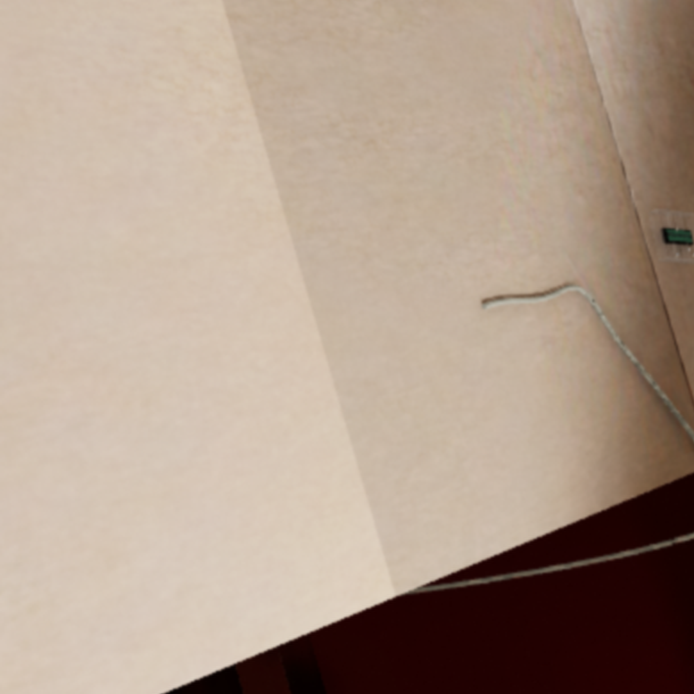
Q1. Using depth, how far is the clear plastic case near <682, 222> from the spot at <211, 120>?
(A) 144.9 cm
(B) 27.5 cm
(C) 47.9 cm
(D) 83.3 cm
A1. (C) 47.9 cm

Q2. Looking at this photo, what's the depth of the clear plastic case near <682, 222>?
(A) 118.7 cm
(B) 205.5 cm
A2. (A) 118.7 cm

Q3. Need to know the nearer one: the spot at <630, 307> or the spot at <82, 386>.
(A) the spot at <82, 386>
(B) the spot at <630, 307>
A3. (A) the spot at <82, 386>

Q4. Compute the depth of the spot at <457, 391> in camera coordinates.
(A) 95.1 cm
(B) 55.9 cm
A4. (A) 95.1 cm

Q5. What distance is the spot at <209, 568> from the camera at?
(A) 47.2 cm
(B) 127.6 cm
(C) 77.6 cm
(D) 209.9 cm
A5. (C) 77.6 cm

